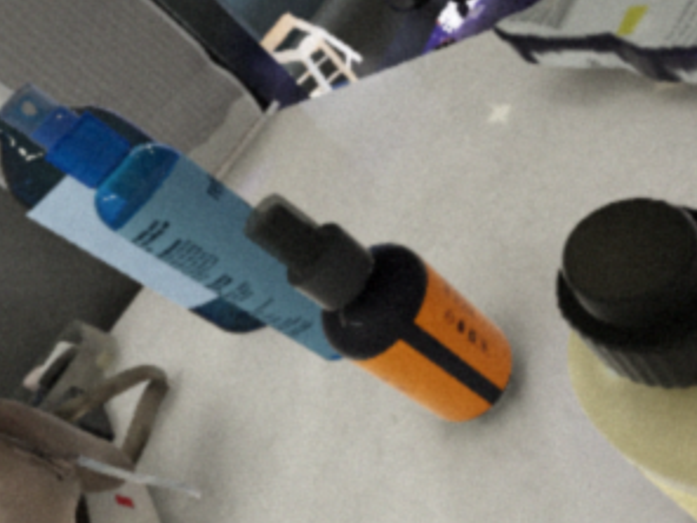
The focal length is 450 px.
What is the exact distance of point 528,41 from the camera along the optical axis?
0.25m

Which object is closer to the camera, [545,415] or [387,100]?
[545,415]

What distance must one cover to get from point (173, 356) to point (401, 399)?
0.30 metres

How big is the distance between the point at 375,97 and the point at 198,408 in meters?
0.34

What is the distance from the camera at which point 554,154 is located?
0.800ft

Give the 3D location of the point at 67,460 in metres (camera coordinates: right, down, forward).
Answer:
(-0.141, 0.099, 0.253)

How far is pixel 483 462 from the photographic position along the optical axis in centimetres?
18.2

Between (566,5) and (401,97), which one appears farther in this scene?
(401,97)

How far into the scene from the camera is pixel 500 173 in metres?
0.27

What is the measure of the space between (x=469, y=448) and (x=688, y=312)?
148mm

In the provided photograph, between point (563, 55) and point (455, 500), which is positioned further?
point (563, 55)

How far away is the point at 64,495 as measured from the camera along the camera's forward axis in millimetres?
235

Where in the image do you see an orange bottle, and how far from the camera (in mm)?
(436, 363), 164 mm

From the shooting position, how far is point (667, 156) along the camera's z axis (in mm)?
193

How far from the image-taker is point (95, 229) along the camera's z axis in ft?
0.96

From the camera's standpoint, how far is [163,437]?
1.244ft

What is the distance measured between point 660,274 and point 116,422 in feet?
1.63

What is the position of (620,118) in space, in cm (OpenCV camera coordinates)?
(14.6, -7.6, 22.4)
